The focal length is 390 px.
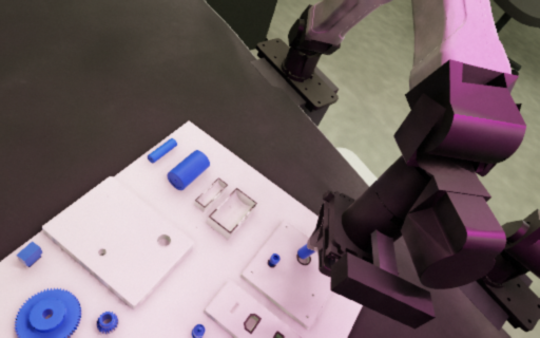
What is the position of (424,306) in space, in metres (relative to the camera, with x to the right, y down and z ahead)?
(0.133, 0.118, 0.331)

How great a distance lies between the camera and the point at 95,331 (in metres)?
0.427

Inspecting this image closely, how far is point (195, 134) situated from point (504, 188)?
6.193 ft

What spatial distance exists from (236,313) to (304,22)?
1.613 ft

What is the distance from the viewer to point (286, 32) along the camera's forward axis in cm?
222.9

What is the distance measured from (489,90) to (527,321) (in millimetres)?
474

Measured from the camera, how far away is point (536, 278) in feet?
5.496

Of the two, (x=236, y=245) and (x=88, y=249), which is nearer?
(x=88, y=249)

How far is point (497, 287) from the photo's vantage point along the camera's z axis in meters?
0.613

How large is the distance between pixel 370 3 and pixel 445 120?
295 mm

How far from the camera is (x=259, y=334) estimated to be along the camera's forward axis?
46.6cm

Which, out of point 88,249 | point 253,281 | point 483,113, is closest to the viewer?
point 483,113

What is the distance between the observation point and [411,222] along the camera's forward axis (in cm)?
31.8

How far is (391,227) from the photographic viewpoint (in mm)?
366

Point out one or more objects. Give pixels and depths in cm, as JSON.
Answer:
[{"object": "large blue gear", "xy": [60, 308], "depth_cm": 41.2}, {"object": "narrow blue cylinder", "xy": [151, 157], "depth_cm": 56.5}, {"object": "small blue gear", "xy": [99, 325], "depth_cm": 42.2}, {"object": "large blue cylinder", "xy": [190, 167], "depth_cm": 54.9}]

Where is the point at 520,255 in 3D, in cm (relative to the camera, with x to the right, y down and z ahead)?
(34.5, 11.8, 53.1)

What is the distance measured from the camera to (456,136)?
28.7 cm

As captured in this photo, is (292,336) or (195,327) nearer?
(195,327)
